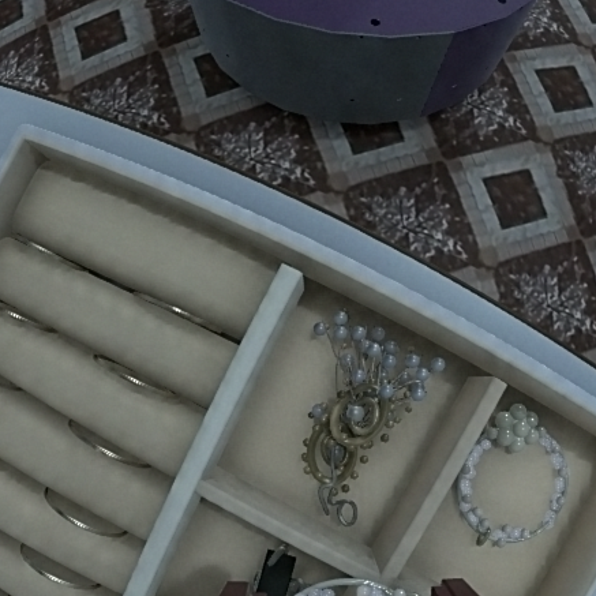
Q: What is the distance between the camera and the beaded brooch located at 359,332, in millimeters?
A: 112 mm
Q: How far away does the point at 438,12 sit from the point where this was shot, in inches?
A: 25.1 in
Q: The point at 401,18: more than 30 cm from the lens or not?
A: yes
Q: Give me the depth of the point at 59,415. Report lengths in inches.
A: 4.3 in
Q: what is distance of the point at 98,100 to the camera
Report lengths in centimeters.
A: 95.5 cm
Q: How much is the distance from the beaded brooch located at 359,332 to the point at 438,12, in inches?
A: 26.2 in
